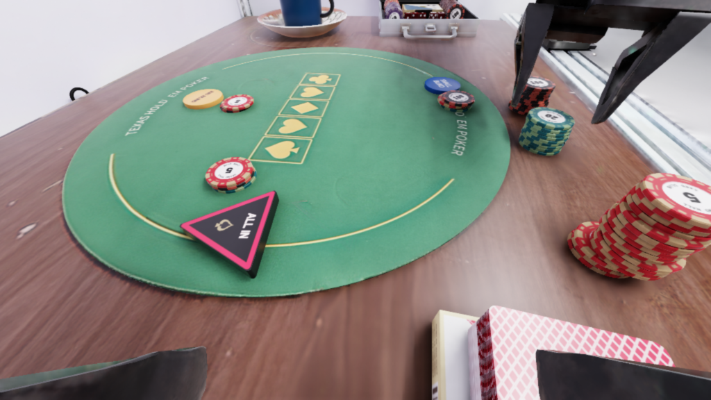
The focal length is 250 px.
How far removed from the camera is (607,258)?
15.8cm

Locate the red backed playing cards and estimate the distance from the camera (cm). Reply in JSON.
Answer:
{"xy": [473, 378], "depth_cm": 10.9}

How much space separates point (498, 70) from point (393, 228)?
0.381 metres

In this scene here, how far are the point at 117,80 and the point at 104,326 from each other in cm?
44.1

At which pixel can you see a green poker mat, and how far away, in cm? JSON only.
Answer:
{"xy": [148, 164], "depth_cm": 24.6}

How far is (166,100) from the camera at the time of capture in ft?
1.123

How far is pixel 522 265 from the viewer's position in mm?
171

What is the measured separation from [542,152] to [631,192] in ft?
0.374

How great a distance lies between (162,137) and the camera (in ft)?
0.916

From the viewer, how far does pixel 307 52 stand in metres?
0.469

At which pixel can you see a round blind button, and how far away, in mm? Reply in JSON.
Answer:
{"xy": [192, 102], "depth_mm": 323}

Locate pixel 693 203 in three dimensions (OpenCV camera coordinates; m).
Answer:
(0.175, 0.002, 0.130)

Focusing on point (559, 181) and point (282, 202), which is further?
point (559, 181)

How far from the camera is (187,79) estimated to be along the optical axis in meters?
0.391

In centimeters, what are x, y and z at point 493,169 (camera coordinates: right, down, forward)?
(13.0, -2.9, 23.7)

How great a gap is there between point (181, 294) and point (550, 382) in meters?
0.186

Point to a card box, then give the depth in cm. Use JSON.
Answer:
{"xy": [445, 374], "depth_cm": 11.4}

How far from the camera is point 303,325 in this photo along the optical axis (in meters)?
0.146

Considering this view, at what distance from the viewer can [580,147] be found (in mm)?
265

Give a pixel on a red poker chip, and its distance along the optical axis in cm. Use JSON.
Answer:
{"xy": [643, 259], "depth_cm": 14.4}

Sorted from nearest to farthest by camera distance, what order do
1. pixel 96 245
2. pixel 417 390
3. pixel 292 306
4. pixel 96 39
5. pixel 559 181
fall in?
pixel 417 390 < pixel 292 306 < pixel 96 245 < pixel 559 181 < pixel 96 39
